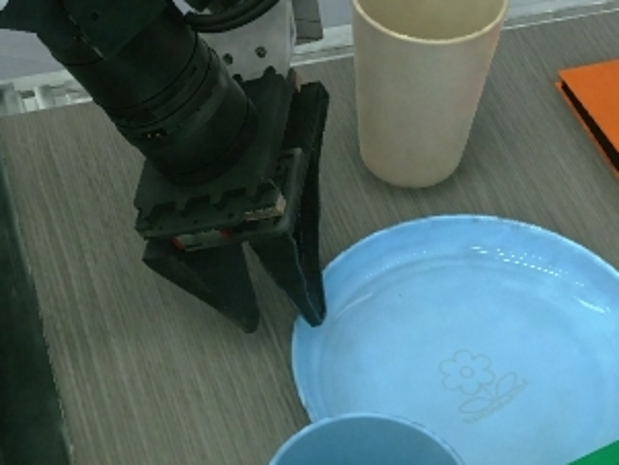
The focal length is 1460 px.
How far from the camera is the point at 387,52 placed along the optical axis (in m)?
0.789

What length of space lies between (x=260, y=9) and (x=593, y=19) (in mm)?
399

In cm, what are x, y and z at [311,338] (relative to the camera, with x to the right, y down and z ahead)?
(0.1, 5.6, 78.0)

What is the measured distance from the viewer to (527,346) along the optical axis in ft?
2.614

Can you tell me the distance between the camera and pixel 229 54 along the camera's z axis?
2.465ft

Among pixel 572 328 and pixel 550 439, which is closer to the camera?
pixel 550 439

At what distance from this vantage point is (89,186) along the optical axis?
0.873 m

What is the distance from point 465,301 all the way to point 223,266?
147 millimetres

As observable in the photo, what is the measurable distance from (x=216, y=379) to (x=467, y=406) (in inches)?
5.27

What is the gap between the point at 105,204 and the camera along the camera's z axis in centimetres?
86.3

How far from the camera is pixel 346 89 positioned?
93.9 centimetres

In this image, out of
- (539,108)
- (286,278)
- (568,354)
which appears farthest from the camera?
(539,108)

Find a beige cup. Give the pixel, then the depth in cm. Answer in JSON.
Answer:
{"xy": [426, 114], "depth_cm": 81.9}

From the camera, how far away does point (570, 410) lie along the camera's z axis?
76.9 centimetres

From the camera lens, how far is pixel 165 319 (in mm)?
806

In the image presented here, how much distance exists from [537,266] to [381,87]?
135mm

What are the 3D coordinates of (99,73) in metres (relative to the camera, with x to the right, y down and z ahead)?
(-0.093, -0.071, 0.650)

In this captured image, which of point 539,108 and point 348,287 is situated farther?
point 539,108
